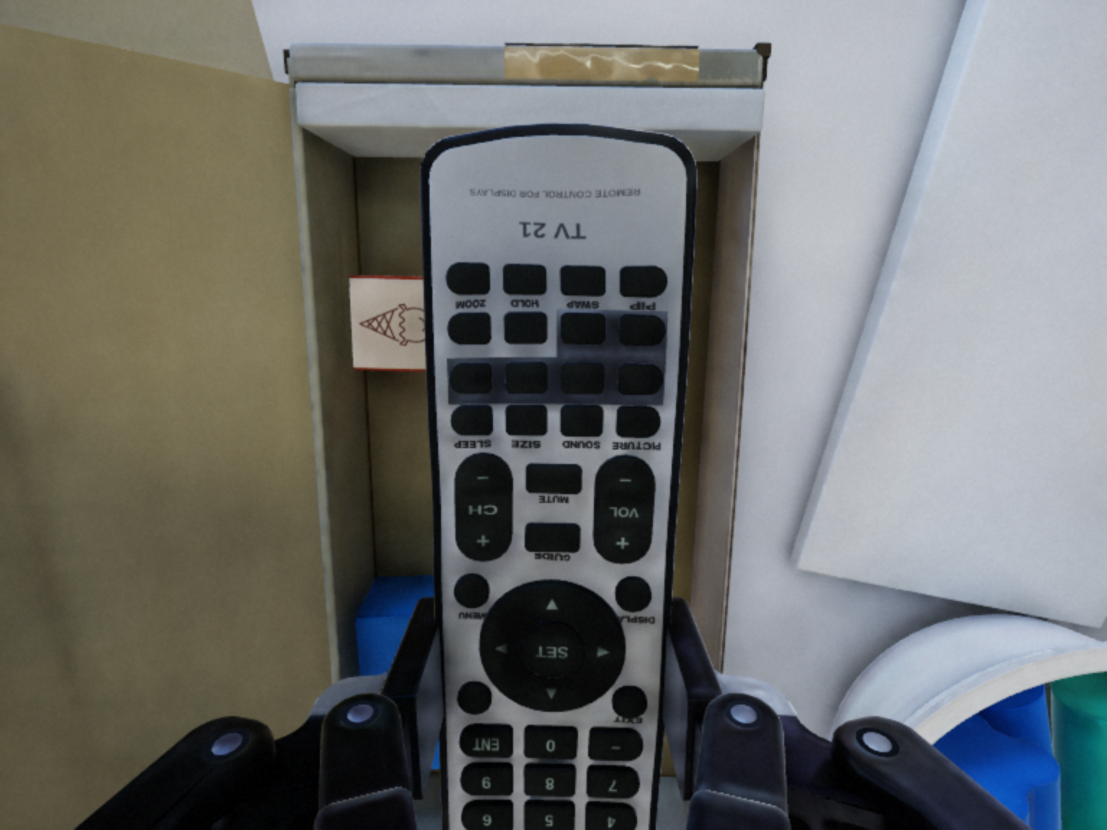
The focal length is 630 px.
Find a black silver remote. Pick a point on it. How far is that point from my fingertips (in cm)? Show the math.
Where the fingertips would meet: pixel (552, 627), depth ≈ 14.9 cm
Black silver remote: pixel (561, 509), depth ≈ 12.4 cm
Forward = object depth - fingertip depth = 12.4 - 14.9 = -2.5 cm
Right of the fingertips ≈ 0.2 cm
Down from the fingertips ≈ -3.2 cm
Straight-line distance = √(forward² + right² + down²) = √((-2.5)² + 0.2² + (-3.2)²) = 4.1 cm
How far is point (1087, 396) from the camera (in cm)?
20.9
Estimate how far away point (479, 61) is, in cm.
15.6
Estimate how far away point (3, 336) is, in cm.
12.6
